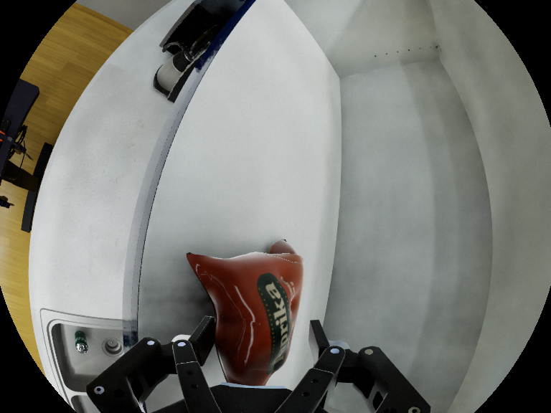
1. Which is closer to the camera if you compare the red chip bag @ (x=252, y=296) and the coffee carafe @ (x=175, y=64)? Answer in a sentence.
Of the red chip bag @ (x=252, y=296) and the coffee carafe @ (x=175, y=64), the one in front from the camera's view is the red chip bag.
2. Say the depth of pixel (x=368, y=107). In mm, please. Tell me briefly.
The range from the camera to pixel (x=368, y=107) is 397 millimeters.
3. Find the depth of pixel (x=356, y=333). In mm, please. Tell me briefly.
Pixel (x=356, y=333) lies at roughly 290 millimeters from the camera.
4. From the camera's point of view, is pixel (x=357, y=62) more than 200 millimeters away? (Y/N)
Y
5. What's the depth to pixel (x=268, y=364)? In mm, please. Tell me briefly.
Looking through the camera, pixel (x=268, y=364) is about 99 millimeters away.
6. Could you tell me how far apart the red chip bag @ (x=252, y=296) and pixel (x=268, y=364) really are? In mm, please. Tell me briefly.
The red chip bag @ (x=252, y=296) and pixel (x=268, y=364) are 51 millimeters apart.
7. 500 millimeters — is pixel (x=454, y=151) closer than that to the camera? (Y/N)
Y
